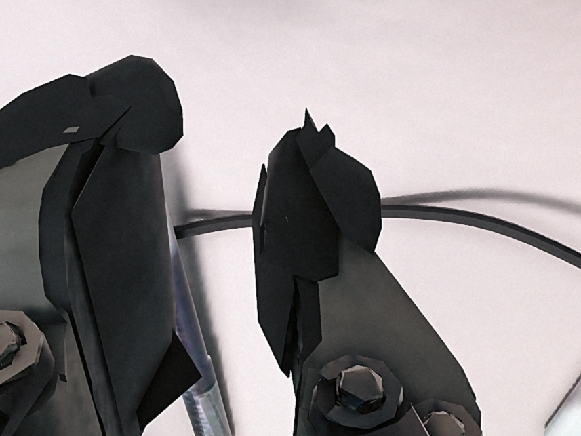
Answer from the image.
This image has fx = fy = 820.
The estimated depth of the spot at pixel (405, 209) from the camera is 22.1 centimeters.
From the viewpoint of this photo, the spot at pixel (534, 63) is 19.9 centimeters away.
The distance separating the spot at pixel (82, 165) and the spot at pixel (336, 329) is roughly 3.6 centimeters.
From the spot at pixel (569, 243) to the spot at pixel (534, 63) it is 6.1 centimeters.
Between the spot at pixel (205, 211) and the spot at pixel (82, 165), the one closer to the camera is the spot at pixel (82, 165).
